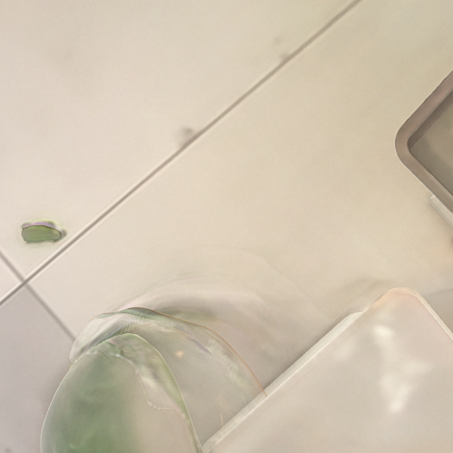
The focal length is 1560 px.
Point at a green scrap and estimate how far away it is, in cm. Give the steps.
Position in the image: (36, 234)
Endpoints: (21, 233), (61, 233)
Size in the image = 61 - 21 = 40 px
Physical size: about 4.5 cm
Distance from the camera = focal length * physical size / size in the image = 1560 * 4.5 / 40 = 175.5 cm
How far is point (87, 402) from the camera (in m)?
1.66
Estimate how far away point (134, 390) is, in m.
1.66
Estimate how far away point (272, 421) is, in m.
1.65
